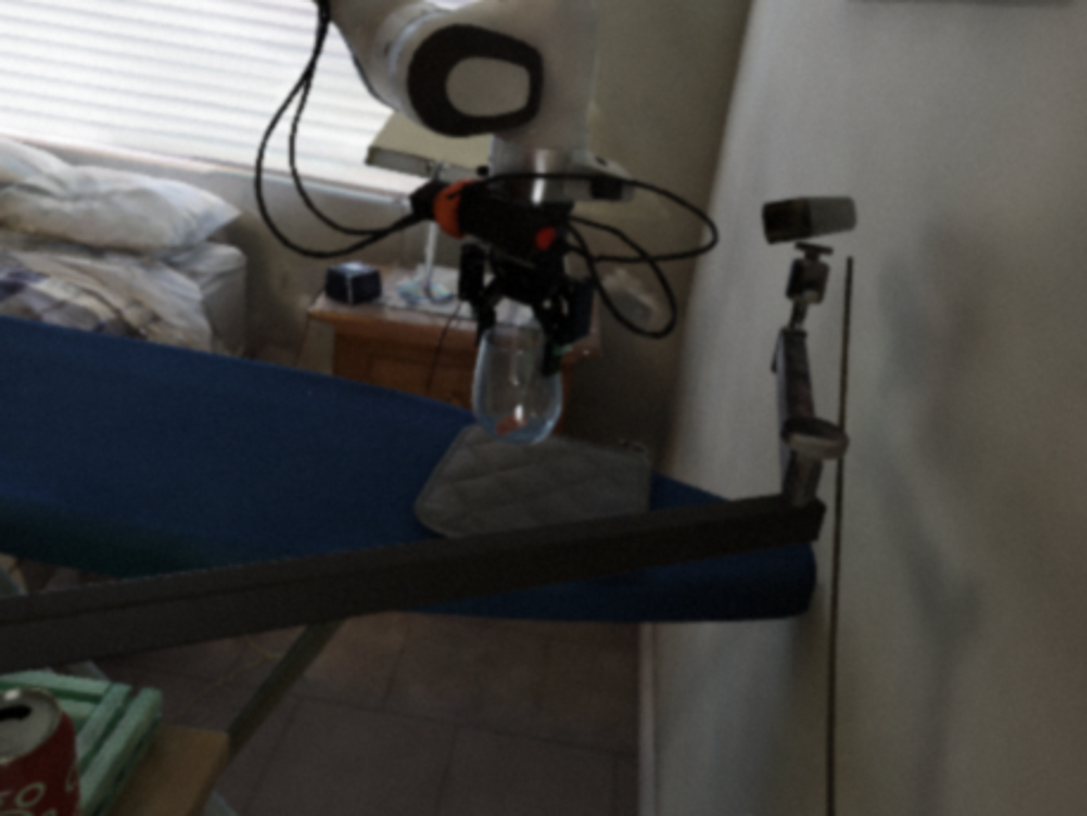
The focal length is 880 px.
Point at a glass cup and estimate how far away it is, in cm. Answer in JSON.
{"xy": [499, 383], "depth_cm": 83.6}
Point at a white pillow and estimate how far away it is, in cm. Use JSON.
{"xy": [103, 195], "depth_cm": 188.3}
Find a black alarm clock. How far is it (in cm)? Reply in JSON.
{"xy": [369, 281], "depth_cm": 197.7}
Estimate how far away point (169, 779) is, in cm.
64.6
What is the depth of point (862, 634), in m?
0.70
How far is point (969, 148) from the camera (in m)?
0.65
